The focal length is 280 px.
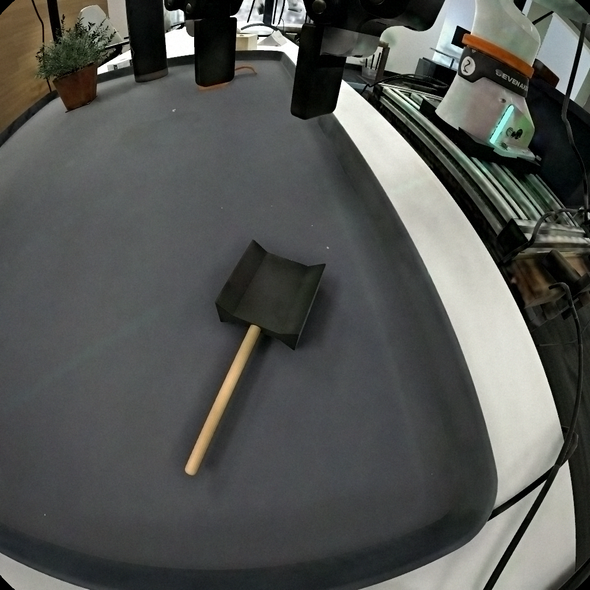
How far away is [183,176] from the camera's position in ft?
0.686

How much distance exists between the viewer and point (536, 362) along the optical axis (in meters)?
0.151

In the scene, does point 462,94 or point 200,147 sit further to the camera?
point 462,94

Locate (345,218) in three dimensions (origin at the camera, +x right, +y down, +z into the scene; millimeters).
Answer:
(37, -56, 197)

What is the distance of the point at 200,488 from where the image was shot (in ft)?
0.326

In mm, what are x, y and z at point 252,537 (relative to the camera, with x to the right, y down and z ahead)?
(-19, 106, 89)

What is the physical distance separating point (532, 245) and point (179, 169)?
0.398m

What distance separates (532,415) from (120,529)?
0.818 ft

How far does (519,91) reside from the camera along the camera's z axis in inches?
9.65

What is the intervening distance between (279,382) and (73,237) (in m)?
0.188

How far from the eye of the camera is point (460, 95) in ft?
1.013

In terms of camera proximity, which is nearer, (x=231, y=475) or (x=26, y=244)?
(x=231, y=475)

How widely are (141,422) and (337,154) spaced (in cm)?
26.4

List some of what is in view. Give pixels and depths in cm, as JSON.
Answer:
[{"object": "cable", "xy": [546, 488], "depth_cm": 8.5}, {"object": "black scoop", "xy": [289, 289], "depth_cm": 14.3}, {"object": "black bottle", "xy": [144, 64], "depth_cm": 34.9}, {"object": "potted plant", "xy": [83, 84], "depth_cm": 29.6}]

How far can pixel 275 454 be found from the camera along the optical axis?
4.42 inches

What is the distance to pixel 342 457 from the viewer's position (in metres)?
0.114

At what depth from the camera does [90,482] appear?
0.089m

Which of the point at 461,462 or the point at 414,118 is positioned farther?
the point at 414,118
